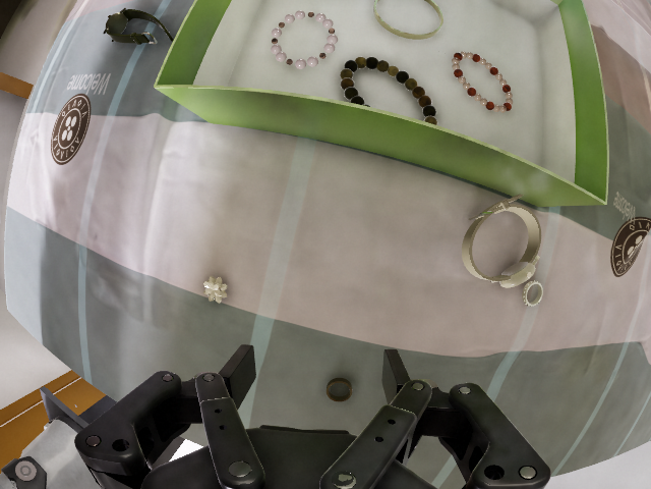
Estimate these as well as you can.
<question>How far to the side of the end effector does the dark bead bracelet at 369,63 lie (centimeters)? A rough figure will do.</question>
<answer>It's 3 centimeters to the right.</answer>
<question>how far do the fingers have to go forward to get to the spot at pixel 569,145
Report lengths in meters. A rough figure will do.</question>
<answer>About 0.01 meters.</answer>
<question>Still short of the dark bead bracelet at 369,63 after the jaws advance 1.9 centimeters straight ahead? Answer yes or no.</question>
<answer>Yes</answer>
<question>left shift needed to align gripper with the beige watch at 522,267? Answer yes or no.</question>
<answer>No</answer>
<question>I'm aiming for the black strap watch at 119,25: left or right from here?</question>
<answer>It's left for the black strap watch at 119,25.</answer>
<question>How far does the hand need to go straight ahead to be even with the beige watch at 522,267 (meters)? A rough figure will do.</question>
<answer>Something like 0.02 meters.</answer>
